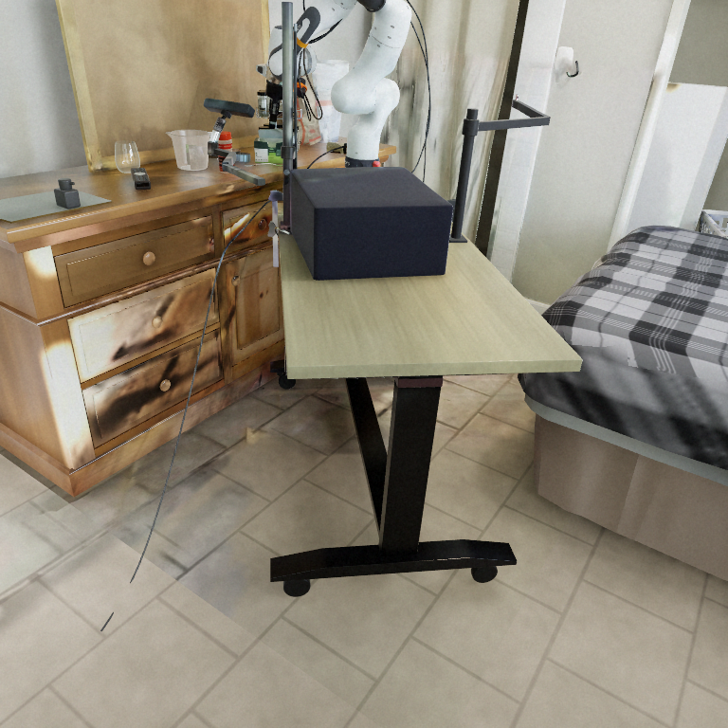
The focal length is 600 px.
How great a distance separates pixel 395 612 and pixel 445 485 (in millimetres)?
557

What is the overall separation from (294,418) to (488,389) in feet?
2.878

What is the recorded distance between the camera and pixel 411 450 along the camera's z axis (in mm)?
1408

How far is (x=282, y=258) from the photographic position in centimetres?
166.9

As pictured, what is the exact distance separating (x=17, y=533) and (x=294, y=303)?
1140 millimetres

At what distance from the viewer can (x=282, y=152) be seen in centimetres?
180.4

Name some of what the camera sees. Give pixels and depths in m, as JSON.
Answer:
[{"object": "dark box", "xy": [370, 227], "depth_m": 1.498}, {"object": "wooden furniture", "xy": [152, 397], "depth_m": 2.059}, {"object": "plastic measuring pitcher", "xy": [191, 140], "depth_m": 2.035}]

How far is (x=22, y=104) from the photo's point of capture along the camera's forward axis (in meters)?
1.881

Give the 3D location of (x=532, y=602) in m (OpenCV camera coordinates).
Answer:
(0.467, 0.661, 1.653)

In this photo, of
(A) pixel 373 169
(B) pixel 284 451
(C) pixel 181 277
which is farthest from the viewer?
(B) pixel 284 451

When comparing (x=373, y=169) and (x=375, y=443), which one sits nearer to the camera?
(x=373, y=169)

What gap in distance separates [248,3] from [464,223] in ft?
4.851

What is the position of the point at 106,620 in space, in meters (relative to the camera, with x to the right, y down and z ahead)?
(-0.662, 0.659, 1.533)

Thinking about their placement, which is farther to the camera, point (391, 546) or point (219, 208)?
point (219, 208)

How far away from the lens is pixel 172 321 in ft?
6.652

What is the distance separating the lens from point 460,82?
2911 millimetres

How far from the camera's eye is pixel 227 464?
2096mm

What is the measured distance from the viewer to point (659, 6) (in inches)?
98.72
